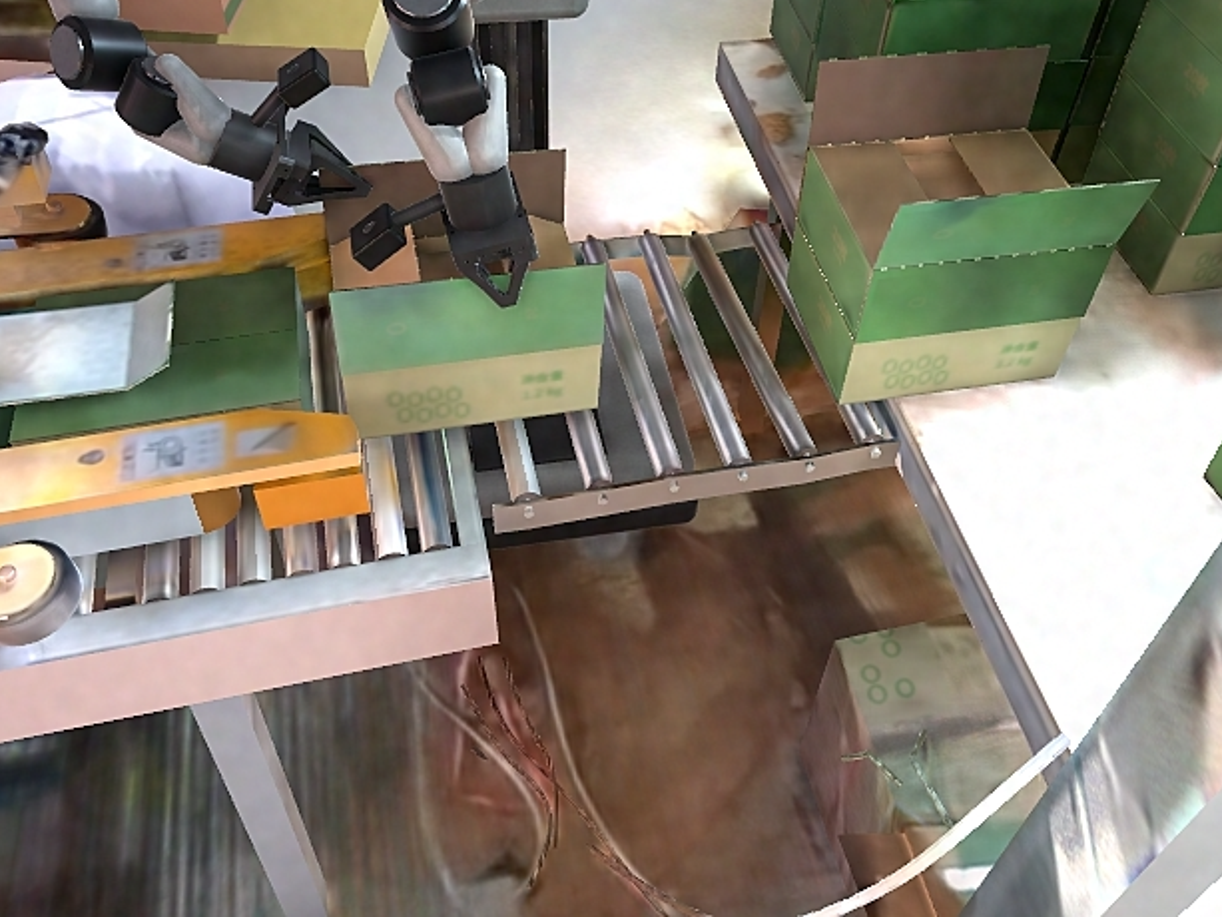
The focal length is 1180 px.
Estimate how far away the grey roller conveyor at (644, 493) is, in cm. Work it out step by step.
Physical size ~ 40.3 cm
Edges: (494, 518), (898, 451)
Size in the image = sqrt((898 - 494)**2 + (518 - 451)**2) = 410 px
Depth = focal length * physical size / size in the image = 1180 * 40.3 / 410 = 116.0 cm
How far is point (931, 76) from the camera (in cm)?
113.4
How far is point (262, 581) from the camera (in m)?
1.011
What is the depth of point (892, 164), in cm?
114.2
